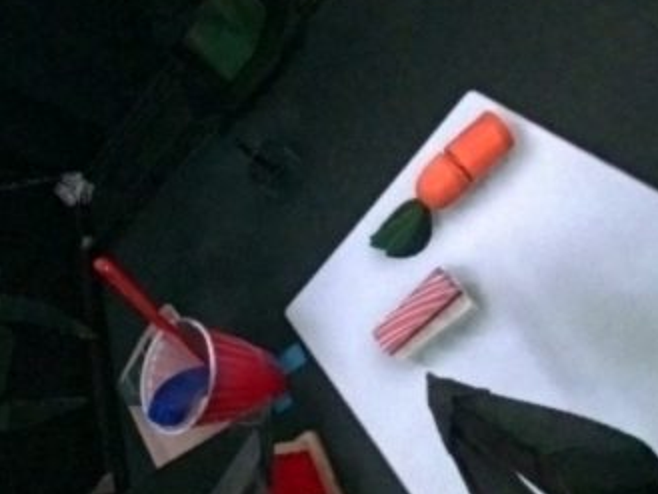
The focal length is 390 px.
[request] Compute the depth of the red utensil @ (193, 355) in camera coordinates. Round it.
[reply] 0.34 m
[request] I need the actual distance from the red utensil @ (193, 355) to the orange toy carrot @ (399, 243), not the on-screen one. Round it.
[reply] 0.21 m
[request] Can you estimate how far the striped toy block @ (461, 315) is from the spot at pixel (1, 331)? Round it.
[reply] 0.30 m
[request] At what distance from the camera does the spot at pixel (251, 231) appear? Round it.
[reply] 0.50 m
[request] How far does the orange toy carrot @ (399, 243) lie from the point of view of this shot? Round it.
[reply] 0.34 m
[request] The spot at pixel (61, 469) and the striped toy block @ (461, 315): which is further from the camera?
[reply] The spot at pixel (61, 469)
